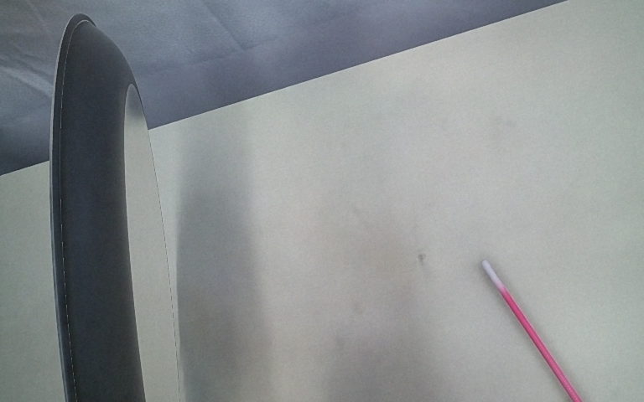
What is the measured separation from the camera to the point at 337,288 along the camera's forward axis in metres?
0.435

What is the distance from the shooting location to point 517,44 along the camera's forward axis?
45.7 centimetres

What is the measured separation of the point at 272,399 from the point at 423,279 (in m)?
0.138

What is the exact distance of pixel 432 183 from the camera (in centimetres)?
44.0

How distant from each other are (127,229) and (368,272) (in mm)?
262

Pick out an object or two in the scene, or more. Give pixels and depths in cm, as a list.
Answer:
- pink thin stick (560, 378): 36.2 cm

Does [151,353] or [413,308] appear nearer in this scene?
[151,353]

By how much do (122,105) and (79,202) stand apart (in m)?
0.061

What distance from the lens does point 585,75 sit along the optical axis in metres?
0.430

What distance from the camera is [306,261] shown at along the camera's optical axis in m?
0.451

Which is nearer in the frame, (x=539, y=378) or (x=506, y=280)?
(x=539, y=378)

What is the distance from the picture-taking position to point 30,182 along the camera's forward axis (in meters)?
0.578

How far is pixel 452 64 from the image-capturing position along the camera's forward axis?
1.541 ft

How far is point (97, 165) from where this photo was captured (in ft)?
0.595

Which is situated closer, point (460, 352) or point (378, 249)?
point (460, 352)

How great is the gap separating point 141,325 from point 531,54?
36.7cm

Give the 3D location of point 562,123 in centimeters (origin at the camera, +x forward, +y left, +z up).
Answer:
(42.3, -17.3, 5.6)

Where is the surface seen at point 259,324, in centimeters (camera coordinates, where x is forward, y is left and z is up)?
(44.5, 4.7, -9.4)
